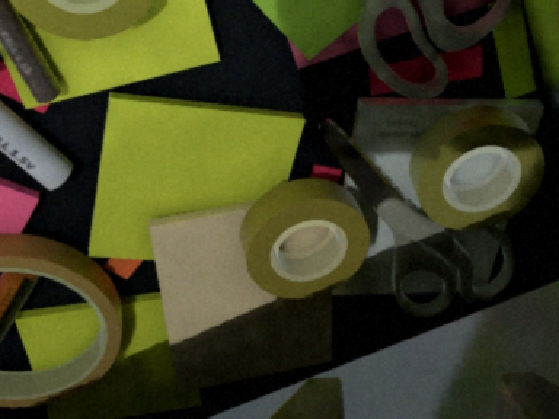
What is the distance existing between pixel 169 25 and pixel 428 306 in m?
0.187

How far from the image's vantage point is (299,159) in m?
0.367

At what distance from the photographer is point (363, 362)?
0.274 m

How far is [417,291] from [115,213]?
0.485ft

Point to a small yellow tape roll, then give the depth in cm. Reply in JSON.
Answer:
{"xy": [444, 136], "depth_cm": 34.9}

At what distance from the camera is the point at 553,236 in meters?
0.414

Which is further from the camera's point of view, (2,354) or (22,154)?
(2,354)

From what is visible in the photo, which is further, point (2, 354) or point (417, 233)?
point (2, 354)

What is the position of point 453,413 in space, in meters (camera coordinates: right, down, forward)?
(0.049, 0.057, 0.248)

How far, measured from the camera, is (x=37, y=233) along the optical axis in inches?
14.62

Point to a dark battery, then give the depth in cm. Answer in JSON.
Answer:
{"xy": [35, 76], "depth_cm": 30.9}

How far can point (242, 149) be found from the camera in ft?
1.153

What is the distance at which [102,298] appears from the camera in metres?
0.371

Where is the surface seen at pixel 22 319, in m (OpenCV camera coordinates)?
(-0.115, 0.049, 0.392)

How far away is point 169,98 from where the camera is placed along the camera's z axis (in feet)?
1.117

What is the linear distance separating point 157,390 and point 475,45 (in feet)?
0.730

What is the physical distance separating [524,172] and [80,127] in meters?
0.179

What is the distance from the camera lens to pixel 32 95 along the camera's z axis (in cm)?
31.6

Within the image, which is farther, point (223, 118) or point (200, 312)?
point (200, 312)

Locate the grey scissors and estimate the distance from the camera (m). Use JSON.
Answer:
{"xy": [393, 207], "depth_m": 0.372}
